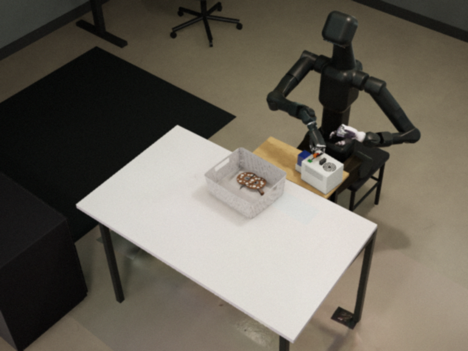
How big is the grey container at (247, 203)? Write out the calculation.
True span ≈ 36.5 cm
Edges: (216, 163), (276, 200)
Apparent span = √((276 - 216)² + (200 - 163)²) = 70 px
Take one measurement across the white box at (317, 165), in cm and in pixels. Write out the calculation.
True span ≈ 20.1 cm
Edges: (306, 158), (338, 179)
Apparent span = √((338 - 306)² + (179 - 158)²) = 38 px
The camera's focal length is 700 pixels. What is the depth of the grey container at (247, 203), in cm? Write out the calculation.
Depth = focal length × true span / apparent span = 700 × 36.5 / 70 = 365.0 cm
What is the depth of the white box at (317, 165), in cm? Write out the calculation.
Depth = focal length × true span / apparent span = 700 × 20.1 / 38 = 370.3 cm
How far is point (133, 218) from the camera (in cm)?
358.0
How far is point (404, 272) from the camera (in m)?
4.24
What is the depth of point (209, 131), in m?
5.23
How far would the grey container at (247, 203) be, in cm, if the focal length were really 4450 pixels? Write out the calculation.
Depth = focal length × true span / apparent span = 4450 × 36.5 / 70 = 2320.4 cm
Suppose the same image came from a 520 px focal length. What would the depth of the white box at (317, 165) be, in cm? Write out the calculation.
Depth = focal length × true span / apparent span = 520 × 20.1 / 38 = 275.1 cm
